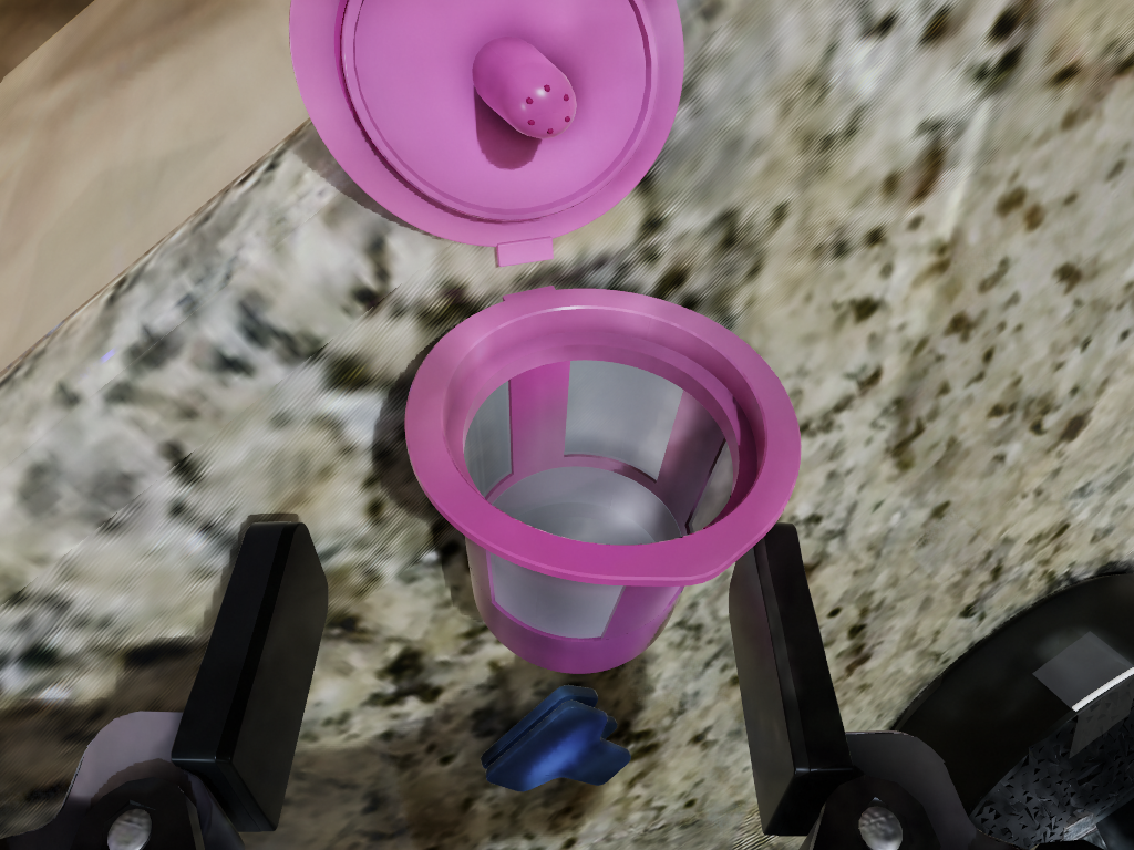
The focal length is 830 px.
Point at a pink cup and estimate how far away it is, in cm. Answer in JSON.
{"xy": [570, 546], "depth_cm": 9.7}
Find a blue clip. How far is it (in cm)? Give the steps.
Location: (532, 752)
Endpoints: (518, 791), (606, 713)
Size in pixels = sqrt((606 - 518)**2 + (791 - 713)**2) = 118 px
Actual size ~ 2.8 cm
Depth = focal length * actual size / size in pixels = 830 * 2.8 / 118 = 19.7 cm
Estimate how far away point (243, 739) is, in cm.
9.8
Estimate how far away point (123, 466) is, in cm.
11.9
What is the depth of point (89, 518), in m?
0.121
